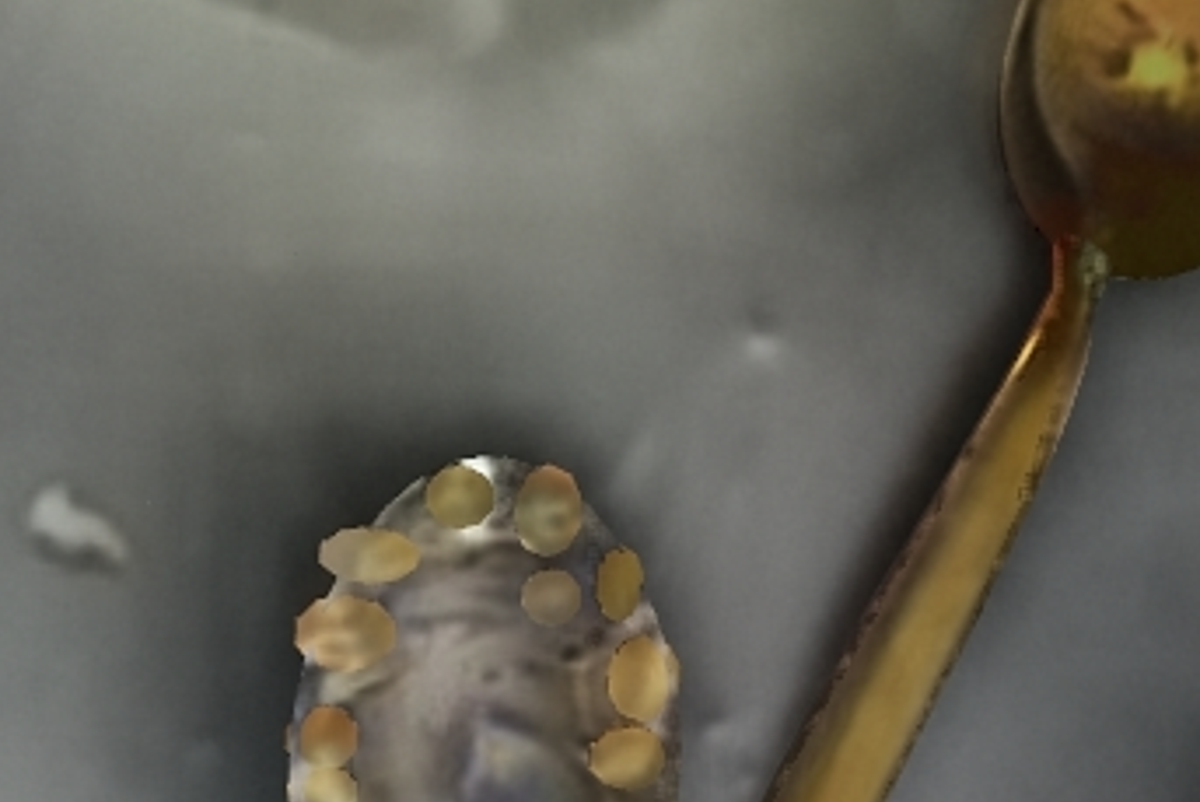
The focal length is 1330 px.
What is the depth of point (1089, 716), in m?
0.184
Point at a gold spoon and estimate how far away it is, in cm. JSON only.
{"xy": [1163, 8], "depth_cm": 18.1}
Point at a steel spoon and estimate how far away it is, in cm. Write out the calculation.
Position in the image: (551, 733)
Endpoints: (286, 794), (677, 794)
Apparent size = 677 - 286 = 391 px
Actual size ≈ 4.7 cm
Depth = focal length * actual size / apparent size = 1330 * 4.7 / 391 = 16.0 cm
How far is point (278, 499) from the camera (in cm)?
16.4
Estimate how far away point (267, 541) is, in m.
0.164
